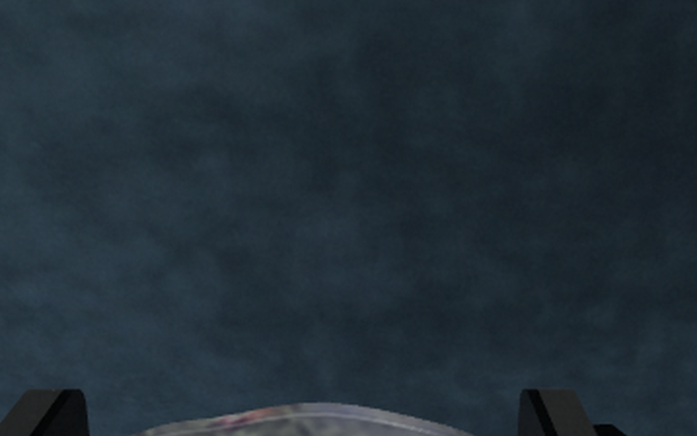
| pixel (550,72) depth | 18.6 cm. |
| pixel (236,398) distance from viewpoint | 25.2 cm. |
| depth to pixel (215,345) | 23.9 cm. |
